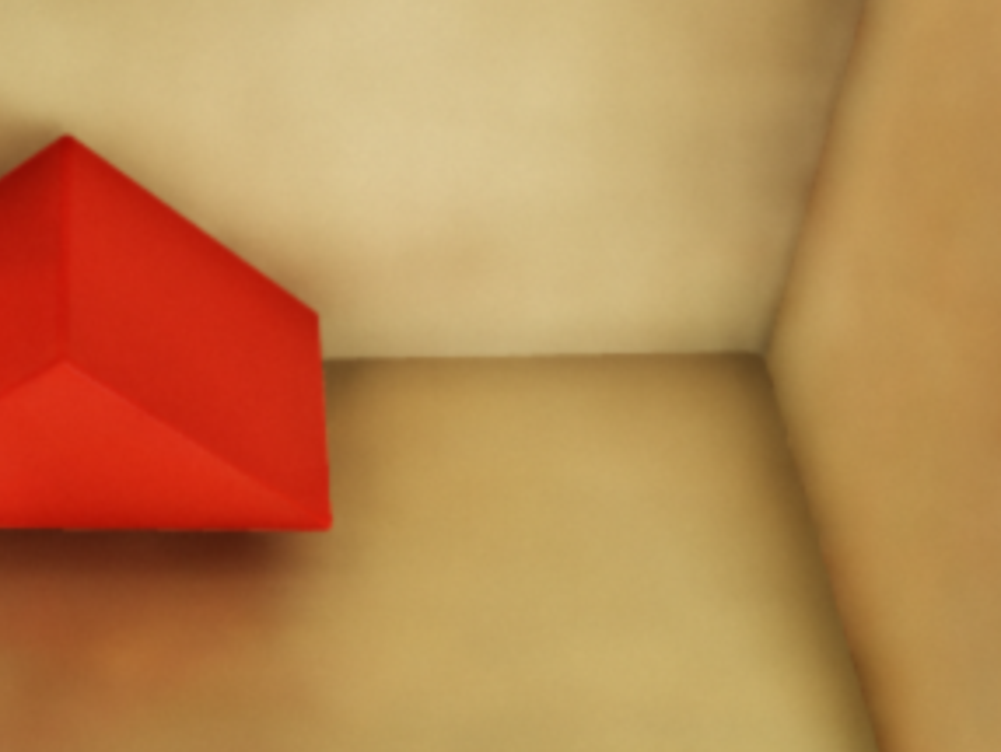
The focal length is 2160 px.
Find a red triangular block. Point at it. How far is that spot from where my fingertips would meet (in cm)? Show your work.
Where the fingertips would meet: at (20, 746), depth ≈ 14.5 cm
Red triangular block: at (71, 278), depth ≈ 18.0 cm
Ahead = object depth - fingertip depth = 18.0 - 14.5 = 3.5 cm
Right of the fingertips ≈ 0.1 cm
Down from the fingertips ≈ -3.6 cm
Distance = √(ahead² + right² + down²) = √(3.5² + 0.1² + (-3.6)²) = 5.0 cm
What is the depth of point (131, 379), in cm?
18.0
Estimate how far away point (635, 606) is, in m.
0.200
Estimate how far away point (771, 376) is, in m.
0.215
